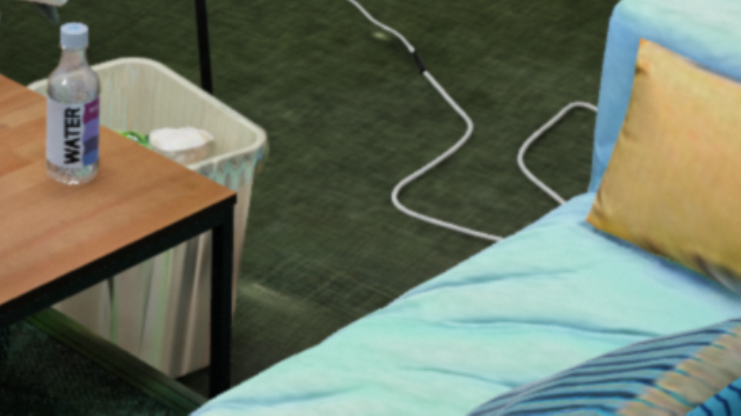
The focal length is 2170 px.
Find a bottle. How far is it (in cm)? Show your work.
Location: (72, 154)
Edges: (47, 115), (99, 115)
Span in pixels = 99 - 47 = 52 px
Physical span ~ 6.2 cm
Distance from the camera = focal length * physical span / span in pixels = 2170 * 6.2 / 52 = 258.7 cm
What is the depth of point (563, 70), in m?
4.05
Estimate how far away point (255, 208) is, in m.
3.53
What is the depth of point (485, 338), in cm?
242.6
